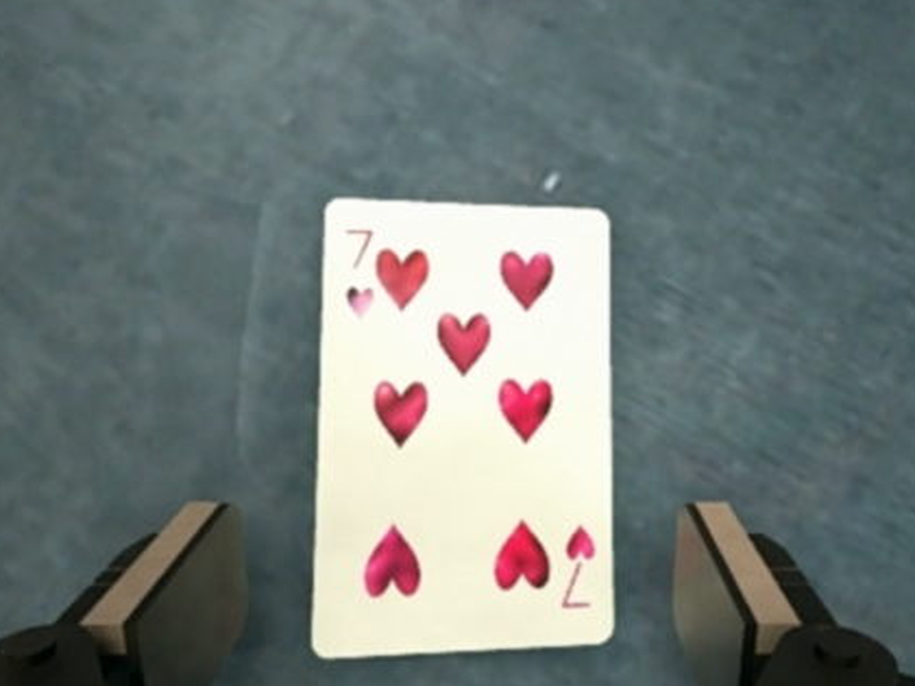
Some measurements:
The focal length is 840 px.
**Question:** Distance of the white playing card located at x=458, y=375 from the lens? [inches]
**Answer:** 6.4 in.

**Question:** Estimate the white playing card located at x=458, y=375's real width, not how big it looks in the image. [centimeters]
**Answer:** 5.6 cm.

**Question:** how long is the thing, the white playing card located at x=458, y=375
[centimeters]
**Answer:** 8.7 cm.

